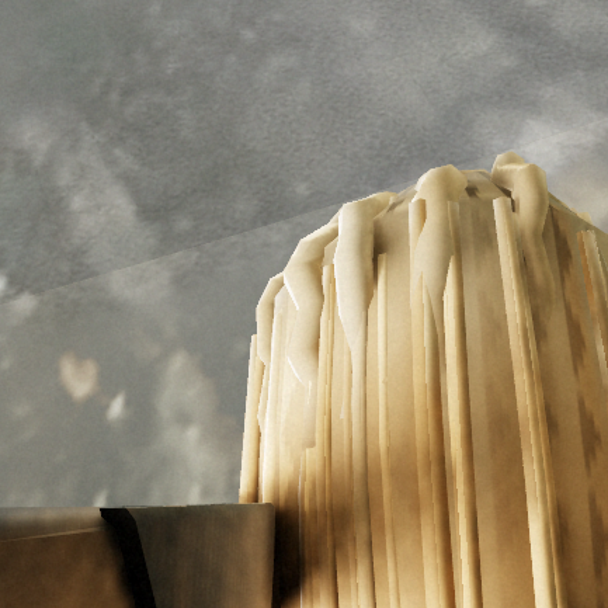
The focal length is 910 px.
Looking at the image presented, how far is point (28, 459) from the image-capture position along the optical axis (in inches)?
8.82

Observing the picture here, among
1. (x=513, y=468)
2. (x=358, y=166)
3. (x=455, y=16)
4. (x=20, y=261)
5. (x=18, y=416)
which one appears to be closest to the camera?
(x=513, y=468)

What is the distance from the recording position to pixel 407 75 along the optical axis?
0.295m

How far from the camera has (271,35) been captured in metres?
0.303

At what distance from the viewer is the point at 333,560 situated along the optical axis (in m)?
0.066

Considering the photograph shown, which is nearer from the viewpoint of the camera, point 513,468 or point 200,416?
point 513,468

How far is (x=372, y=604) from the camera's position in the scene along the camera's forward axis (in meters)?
0.063

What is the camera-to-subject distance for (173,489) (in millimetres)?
221

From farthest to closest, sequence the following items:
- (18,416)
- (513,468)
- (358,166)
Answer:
(358,166), (18,416), (513,468)

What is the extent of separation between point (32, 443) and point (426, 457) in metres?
0.180

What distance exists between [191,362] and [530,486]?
0.182 m

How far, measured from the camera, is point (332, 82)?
0.293m

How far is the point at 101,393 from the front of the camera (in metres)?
0.234

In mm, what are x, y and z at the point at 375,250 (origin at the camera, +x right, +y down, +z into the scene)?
(6, -4, 76)

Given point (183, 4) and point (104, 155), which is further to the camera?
point (183, 4)

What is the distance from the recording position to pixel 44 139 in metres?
0.279

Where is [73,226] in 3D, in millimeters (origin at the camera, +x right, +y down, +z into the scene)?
(-66, -22, 262)

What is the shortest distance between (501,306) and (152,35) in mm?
257

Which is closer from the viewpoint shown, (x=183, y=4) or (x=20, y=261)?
(x=20, y=261)

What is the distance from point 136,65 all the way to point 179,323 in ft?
0.322

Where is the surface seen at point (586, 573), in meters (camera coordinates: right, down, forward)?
(0.020, 0.019, 0.063)
